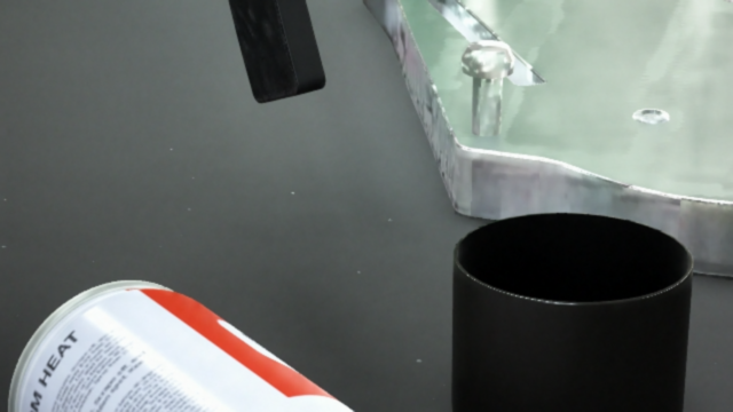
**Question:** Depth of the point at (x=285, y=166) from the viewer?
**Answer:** It's 813 millimeters away.

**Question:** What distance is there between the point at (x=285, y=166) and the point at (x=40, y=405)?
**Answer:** 243 millimeters

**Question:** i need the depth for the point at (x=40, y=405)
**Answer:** The point at (x=40, y=405) sits about 580 millimeters away.

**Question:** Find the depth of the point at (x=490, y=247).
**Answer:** I'd say 629 millimeters.

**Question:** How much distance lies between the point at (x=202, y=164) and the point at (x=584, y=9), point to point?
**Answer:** Somewhere around 150 millimeters.

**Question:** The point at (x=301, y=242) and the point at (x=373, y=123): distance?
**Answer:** Looks like 99 millimeters.

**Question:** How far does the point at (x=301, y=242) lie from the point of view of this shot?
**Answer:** I'd say 758 millimeters.

